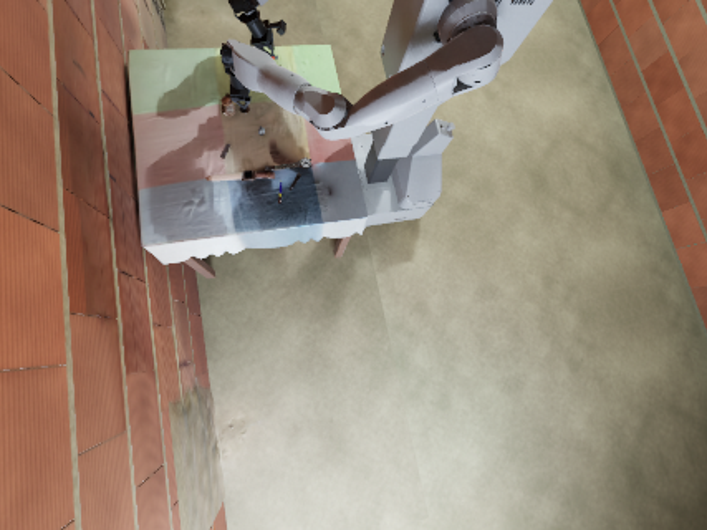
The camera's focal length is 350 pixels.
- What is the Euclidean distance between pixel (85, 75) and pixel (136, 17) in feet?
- My estimate is 2.9 feet.
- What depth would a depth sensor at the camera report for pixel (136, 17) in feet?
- Pixel (136, 17) sits about 5.5 feet away.
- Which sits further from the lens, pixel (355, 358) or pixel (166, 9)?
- pixel (166, 9)
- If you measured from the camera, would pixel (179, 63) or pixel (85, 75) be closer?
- Pixel (85, 75) is the nearer one.
